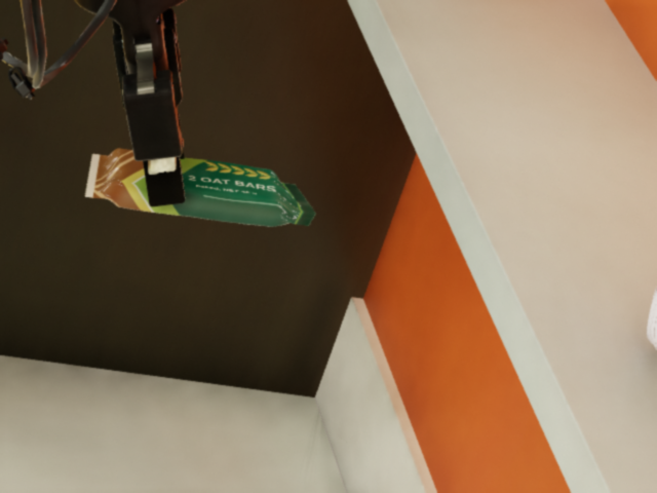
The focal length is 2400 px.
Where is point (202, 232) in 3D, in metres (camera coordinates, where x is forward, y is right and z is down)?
(1.940, -0.102, -0.011)

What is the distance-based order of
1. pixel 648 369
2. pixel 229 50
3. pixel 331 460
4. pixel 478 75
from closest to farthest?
pixel 648 369, pixel 478 75, pixel 229 50, pixel 331 460

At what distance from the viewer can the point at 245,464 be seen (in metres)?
1.94

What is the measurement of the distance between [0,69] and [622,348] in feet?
2.45

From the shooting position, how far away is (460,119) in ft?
4.55

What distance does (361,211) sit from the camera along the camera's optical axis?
1.96m

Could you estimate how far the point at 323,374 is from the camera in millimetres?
2041

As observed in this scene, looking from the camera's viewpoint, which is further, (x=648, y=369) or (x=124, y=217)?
(x=124, y=217)

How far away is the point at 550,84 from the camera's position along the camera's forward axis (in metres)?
1.48

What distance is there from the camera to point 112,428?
6.316ft

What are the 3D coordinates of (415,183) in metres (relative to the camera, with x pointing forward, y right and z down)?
(1.932, 0.070, -0.051)

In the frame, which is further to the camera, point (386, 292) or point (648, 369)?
point (386, 292)

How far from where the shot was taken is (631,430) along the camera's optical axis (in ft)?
3.78

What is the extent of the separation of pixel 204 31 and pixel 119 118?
98 millimetres

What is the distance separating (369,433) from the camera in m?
1.92

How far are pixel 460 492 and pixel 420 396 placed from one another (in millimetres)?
122

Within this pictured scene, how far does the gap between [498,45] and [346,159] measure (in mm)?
440
